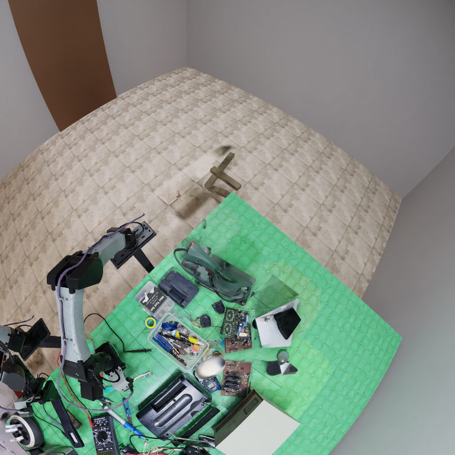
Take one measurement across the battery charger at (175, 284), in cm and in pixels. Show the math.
Actual size ≈ 12.4 cm
Edges: (165, 276), (192, 299)
Size in the image = √((192 − 165)² + (299 − 276)²) = 35 px
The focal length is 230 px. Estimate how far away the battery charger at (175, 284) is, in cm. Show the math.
Depth = focal length × actual size ÷ size in the image = 230 × 12.4 ÷ 35 = 81.5 cm
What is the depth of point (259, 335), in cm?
68.2
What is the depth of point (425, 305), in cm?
77.0
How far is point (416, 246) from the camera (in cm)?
121.8
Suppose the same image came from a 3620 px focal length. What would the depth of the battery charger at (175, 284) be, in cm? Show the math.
Depth = focal length × actual size ÷ size in the image = 3620 × 12.4 ÷ 35 = 1282.5 cm
